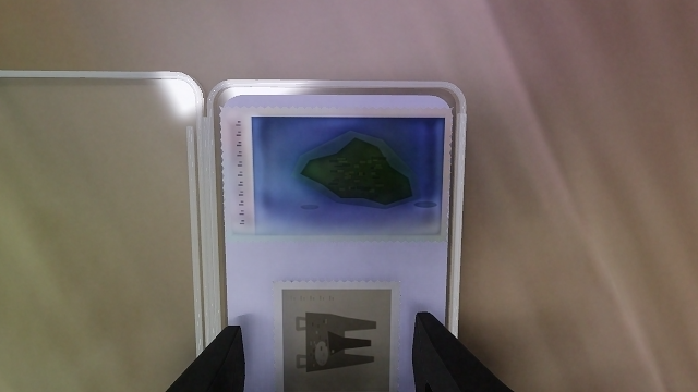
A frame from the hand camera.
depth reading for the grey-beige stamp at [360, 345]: 4.7 inches
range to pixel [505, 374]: 5.1 inches
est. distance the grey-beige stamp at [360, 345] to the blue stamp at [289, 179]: 1.7 inches
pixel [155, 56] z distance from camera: 4.6 inches
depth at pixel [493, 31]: 4.6 inches
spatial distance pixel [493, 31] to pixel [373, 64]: 1.1 inches
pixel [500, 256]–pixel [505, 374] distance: 1.2 inches
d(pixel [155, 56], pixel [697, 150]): 5.1 inches
